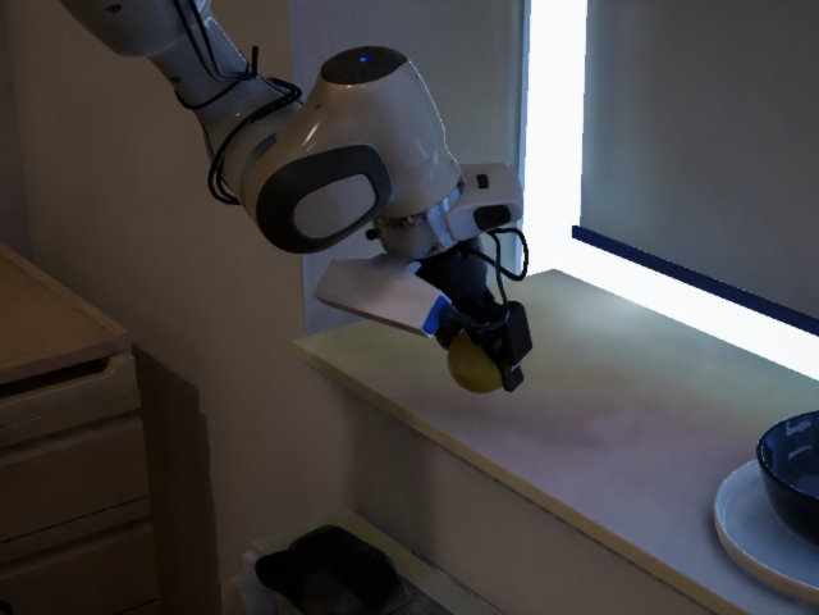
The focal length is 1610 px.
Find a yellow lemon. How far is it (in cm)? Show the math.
Location: (460, 359)
Endpoints: (451, 343), (490, 391)
Span in pixels = √((490 - 451)² + (391 - 343)²) = 62 px
Actual span ≈ 5.7 cm
Distance = focal length × actual span / span in pixels = 1610 × 5.7 / 62 = 148.0 cm
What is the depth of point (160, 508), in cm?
220.9
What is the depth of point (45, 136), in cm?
225.3
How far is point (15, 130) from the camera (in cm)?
233.8
